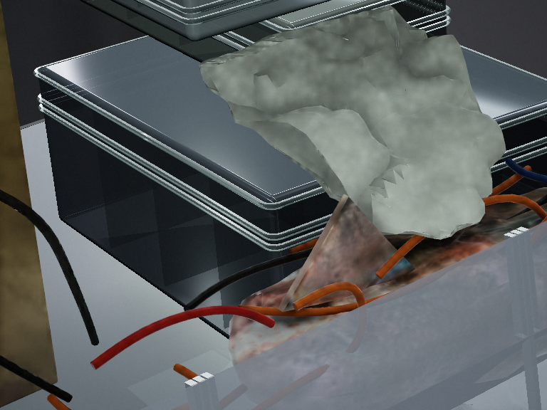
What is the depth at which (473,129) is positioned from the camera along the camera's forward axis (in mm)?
429

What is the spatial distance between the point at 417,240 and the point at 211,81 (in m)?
0.08

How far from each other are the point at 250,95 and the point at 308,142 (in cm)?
2.1

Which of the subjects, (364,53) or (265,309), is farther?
(364,53)

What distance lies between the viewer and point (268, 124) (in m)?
0.43

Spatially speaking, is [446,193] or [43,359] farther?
[43,359]

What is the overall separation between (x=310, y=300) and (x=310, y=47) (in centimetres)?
9.7

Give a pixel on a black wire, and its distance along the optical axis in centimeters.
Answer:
(40,382), 40.2 centimeters

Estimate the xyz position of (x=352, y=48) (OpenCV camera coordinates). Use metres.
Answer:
(0.021, -0.041, 0.454)

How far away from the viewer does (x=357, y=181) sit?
41.0 centimetres

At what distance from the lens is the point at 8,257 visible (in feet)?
1.44

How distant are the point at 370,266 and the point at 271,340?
2.9 cm

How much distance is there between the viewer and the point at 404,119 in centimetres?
43.4

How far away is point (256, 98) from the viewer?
436 mm

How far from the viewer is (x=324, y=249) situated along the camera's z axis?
39.2 cm

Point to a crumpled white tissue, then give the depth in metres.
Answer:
(403,145), 0.426 metres

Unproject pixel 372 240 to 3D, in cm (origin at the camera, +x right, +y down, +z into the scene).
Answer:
(2.3, 0.8, 39.9)

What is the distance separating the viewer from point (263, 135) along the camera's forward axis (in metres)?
0.43

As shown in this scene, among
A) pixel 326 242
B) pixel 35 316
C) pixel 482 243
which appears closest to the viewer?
pixel 326 242
